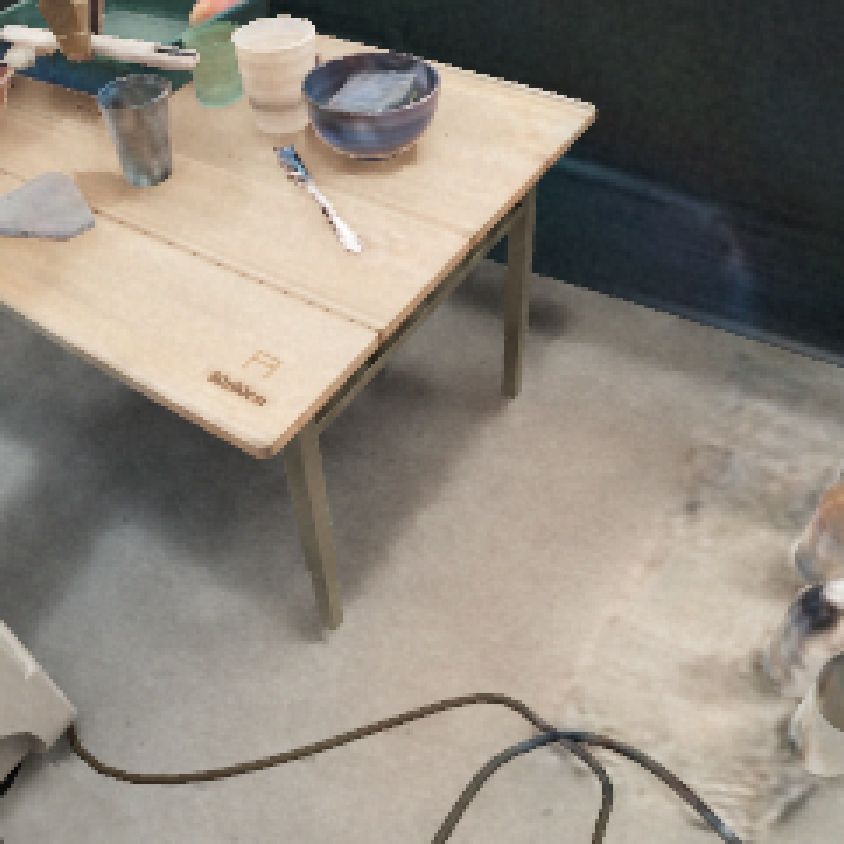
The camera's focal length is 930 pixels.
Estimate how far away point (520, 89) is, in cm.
107.3
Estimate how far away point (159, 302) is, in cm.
78.4
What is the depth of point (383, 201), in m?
0.90
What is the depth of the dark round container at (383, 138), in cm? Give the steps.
Real size ≈ 13.0 cm
Opposite edges: (304, 106), (436, 106)
Size in pixels = 436 - 304 = 132 px
Depth = focal length * real size / size in pixels = 930 * 13.0 / 132 = 91.6 cm
